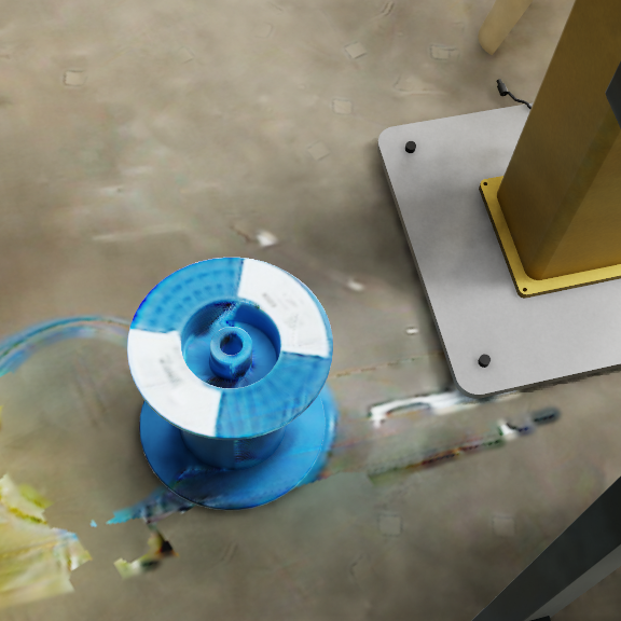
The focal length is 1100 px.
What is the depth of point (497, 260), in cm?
157.8
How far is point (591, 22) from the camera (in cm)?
121.5
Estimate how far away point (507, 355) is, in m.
1.513
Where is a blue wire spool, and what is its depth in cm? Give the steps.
Pixel: (268, 339)
Edge pixels: (135, 384), (324, 384)
Size in pixels = 324 - 135 = 189 px
Real size ~ 20.6 cm
Depth = focal length * real size / size in pixels = 1100 * 20.6 / 189 = 119.9 cm
